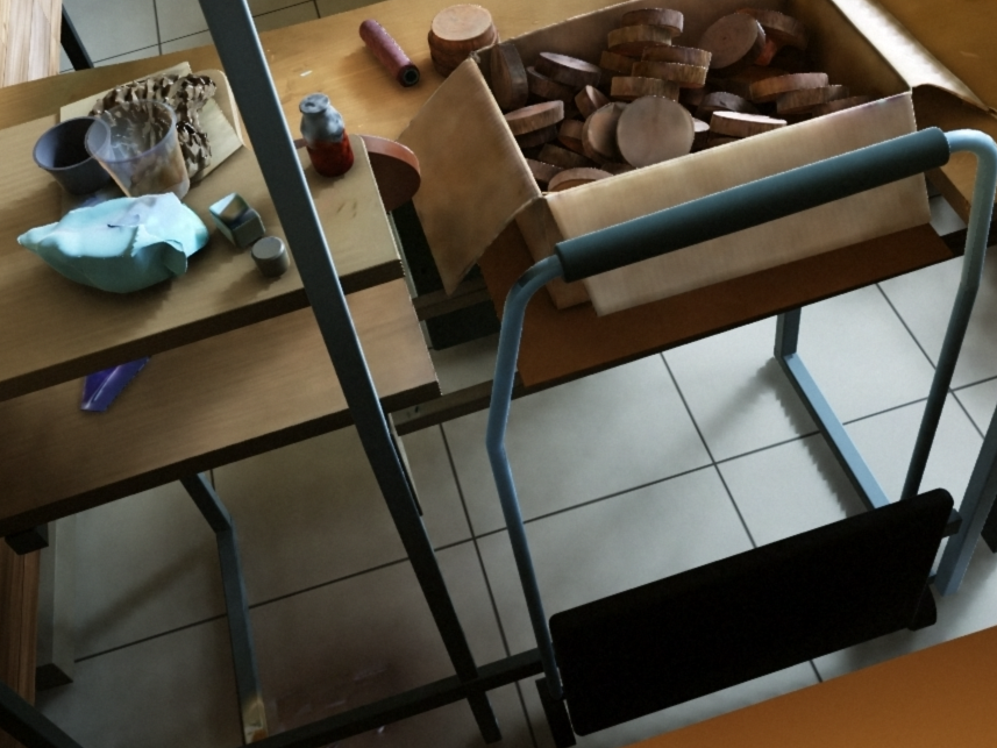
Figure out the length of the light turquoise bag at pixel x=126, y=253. 5.0 in
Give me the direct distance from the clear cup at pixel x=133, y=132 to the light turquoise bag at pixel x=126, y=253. 6.3 in
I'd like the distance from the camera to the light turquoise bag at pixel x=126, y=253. 33.7 in
